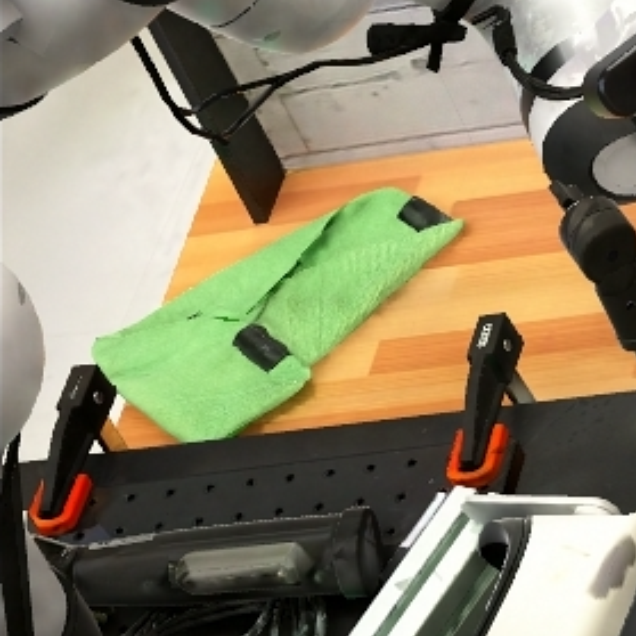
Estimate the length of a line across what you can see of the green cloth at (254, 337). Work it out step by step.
True size ≈ 23.7 cm
Endpoints: (132, 404), (464, 223)
Size in the image = √((464 − 132)² + (404 − 223)²) = 378 px
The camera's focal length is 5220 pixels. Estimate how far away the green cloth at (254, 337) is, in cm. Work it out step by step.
Depth = focal length × true size / size in the image = 5220 × 23.7 / 378 = 327.3 cm
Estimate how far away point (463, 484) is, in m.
2.85
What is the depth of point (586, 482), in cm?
283.9
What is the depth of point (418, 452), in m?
2.89
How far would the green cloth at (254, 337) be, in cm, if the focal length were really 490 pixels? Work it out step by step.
Depth = focal length × true size / size in the image = 490 × 23.7 / 378 = 30.7 cm
